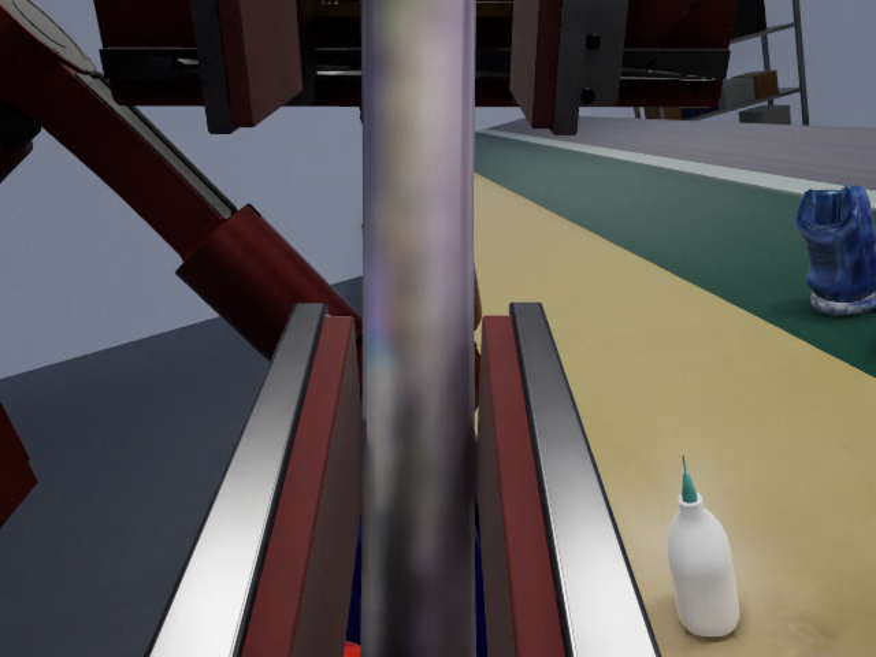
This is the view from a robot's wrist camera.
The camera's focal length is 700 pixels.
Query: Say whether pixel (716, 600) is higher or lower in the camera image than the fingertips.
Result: Lower.
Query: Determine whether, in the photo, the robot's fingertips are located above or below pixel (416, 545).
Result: Above.
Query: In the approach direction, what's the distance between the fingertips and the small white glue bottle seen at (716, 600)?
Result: 7.8 in.
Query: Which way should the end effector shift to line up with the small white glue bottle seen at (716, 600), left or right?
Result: Right.
